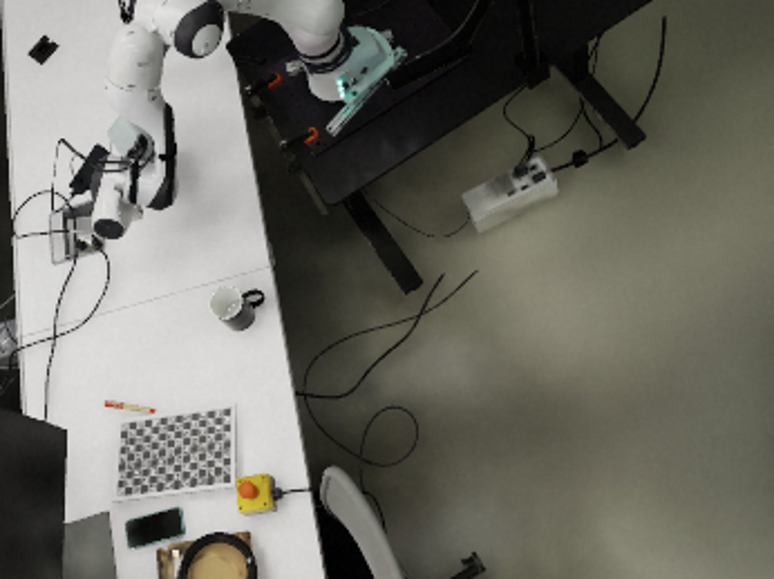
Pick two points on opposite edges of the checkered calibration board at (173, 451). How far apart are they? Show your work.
Real size ≈ 19.9 cm
Edges: (169, 411), (179, 493)
Apparent size = √((179 - 169)² + (493 - 411)²) = 83 px
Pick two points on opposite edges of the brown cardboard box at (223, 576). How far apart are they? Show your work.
Real size ≈ 13.0 cm
Edges: (188, 576), (246, 576)
Apparent size = 246 - 188 = 58 px
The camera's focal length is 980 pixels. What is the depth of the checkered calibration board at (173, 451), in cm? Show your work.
Distance from the camera = focal length · real size / apparent size = 980 · 19.9 / 83 = 235.0 cm
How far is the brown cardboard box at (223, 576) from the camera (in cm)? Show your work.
Distance from the camera = focal length · real size / apparent size = 980 · 13.0 / 58 = 219.7 cm
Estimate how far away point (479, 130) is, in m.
3.192
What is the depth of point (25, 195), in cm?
266.0
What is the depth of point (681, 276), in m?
2.840
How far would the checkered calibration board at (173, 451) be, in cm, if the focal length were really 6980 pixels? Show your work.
Distance from the camera = focal length · real size / apparent size = 6980 · 19.9 / 83 = 1673.5 cm
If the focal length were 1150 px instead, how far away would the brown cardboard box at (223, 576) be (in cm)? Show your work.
Distance from the camera = focal length · real size / apparent size = 1150 · 13.0 / 58 = 257.8 cm
